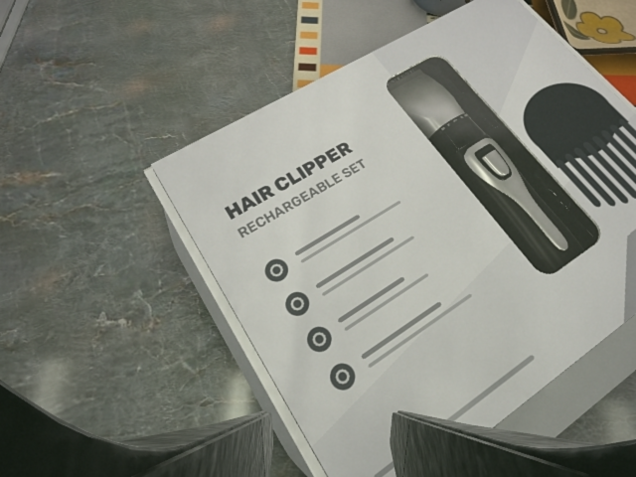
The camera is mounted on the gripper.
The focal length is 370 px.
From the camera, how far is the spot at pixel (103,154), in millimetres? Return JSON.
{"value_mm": 279}
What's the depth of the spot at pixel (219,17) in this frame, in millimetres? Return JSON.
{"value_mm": 323}
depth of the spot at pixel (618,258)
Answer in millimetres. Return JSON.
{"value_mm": 196}
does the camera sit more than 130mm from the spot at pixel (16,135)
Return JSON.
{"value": true}
